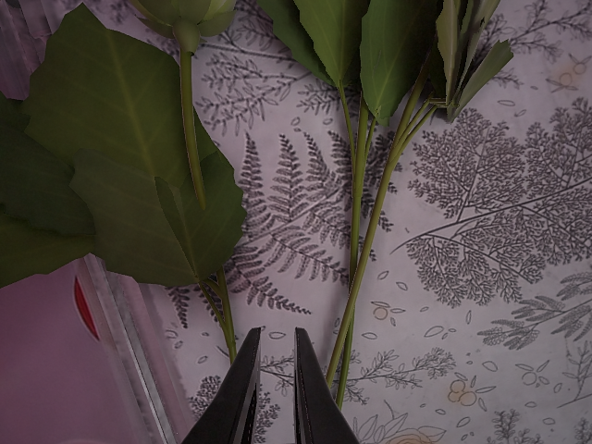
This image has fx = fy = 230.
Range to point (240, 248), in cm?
12.7
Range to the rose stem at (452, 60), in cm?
10.0
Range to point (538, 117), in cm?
12.4
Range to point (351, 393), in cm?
13.3
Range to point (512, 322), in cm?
13.1
